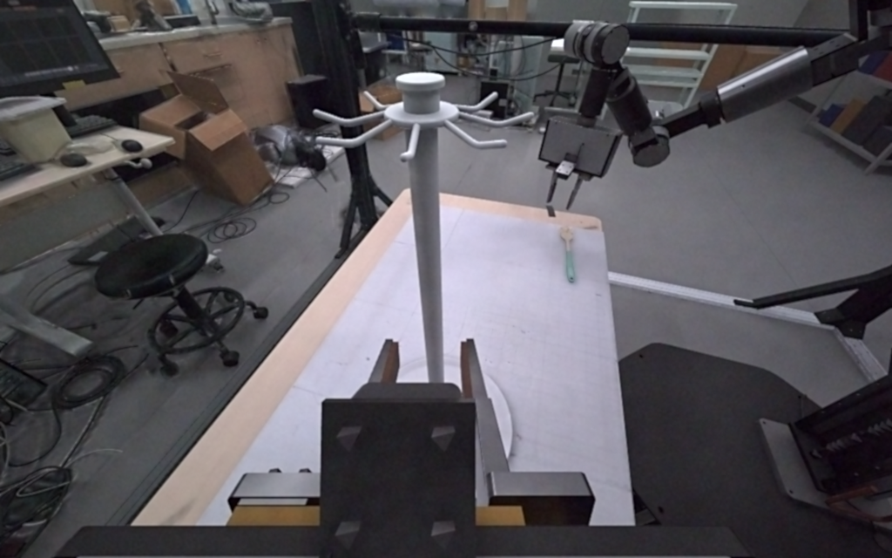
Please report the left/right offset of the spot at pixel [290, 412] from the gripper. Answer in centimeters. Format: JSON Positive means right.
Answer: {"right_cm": -22.3}
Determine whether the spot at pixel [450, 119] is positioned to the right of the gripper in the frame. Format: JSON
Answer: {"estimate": true}
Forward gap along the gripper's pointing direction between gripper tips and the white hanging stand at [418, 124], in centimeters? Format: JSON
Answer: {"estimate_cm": 3.2}
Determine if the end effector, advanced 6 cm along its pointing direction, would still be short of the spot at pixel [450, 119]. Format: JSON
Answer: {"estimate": false}
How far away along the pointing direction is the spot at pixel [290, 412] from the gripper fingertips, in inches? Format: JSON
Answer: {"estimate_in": 8.6}
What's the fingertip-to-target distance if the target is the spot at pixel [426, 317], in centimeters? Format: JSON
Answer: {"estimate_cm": 11.2}
